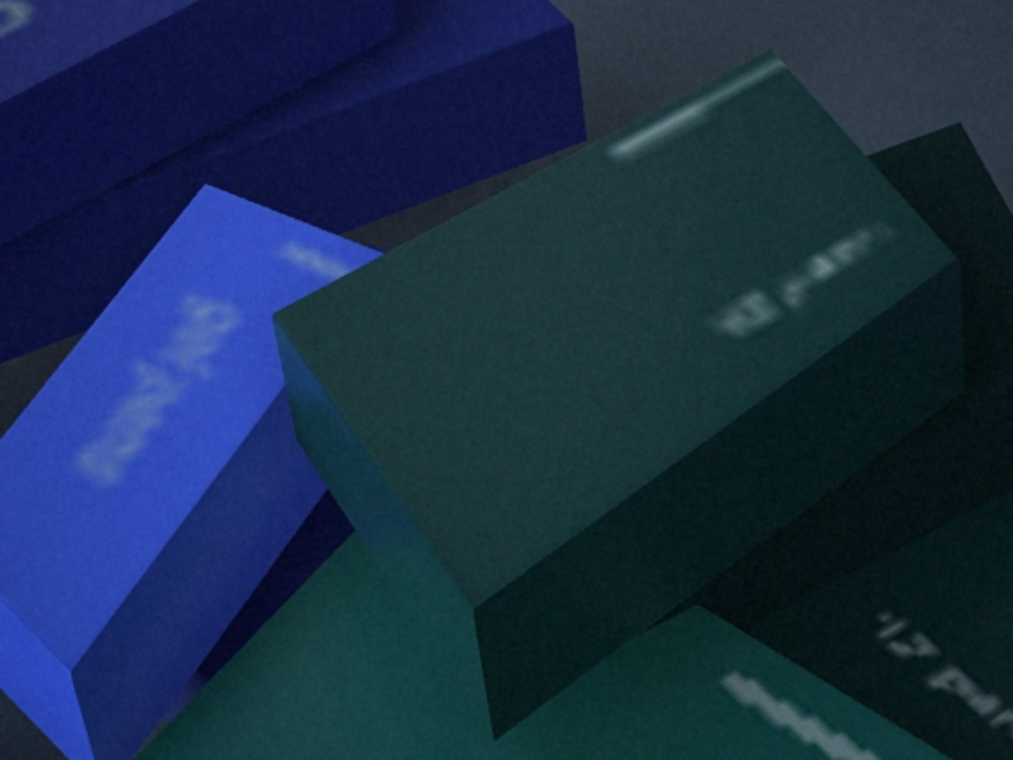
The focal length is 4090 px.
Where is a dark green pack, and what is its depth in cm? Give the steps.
Location: (767, 318)
Endpoints: (363, 540), (896, 189)
Size in the image = sqrt((896 - 363)^2 + (540 - 189)^2) = 638 px
Real size: about 9.1 cm
Depth = focal length * real size / size in the image = 4090 * 9.1 / 638 = 58.3 cm
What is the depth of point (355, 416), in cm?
55.9
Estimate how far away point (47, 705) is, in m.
0.575
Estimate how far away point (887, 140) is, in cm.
73.1
